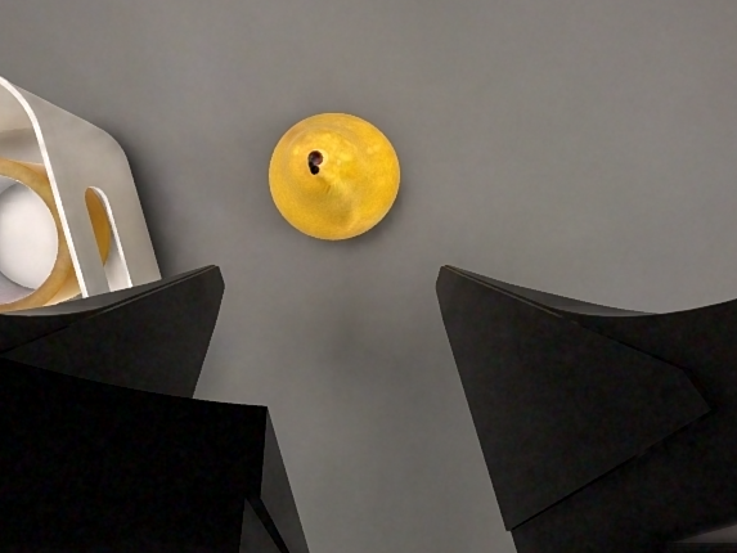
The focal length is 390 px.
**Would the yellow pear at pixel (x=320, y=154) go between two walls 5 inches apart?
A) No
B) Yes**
B

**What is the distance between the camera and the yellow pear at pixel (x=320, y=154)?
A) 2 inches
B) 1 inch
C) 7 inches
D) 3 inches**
C

